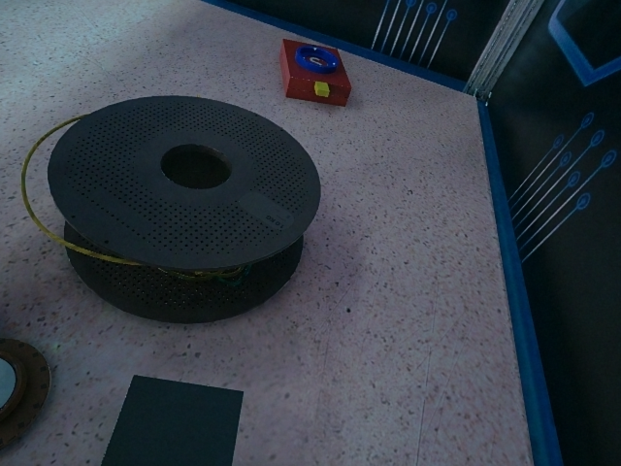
Q: What is the distance between the spot at (236, 132) and the bezel at (313, 51), measured point to point? (in centimeters) Roughly is fine.
A: 30
Q: What is the distance between the red case at (295, 74) and the black spool at (106, 172), measured point to point? (in centimeters) Roughly is fine.
A: 33
Q: What is the distance between the bronze medal at (38, 383) and the spot at (570, 462), measured point to point? (in centimeters) Roughly is fine.
A: 37
Q: What is the distance between the spot at (608, 413) and the spot at (233, 217), measured point to point? (in centimeters) Roughly is fine.
A: 30
Q: What is the distance between the spot at (187, 71) and the spot at (204, 251), measured point to point? (in centimeters) Roughly is fine.
A: 37
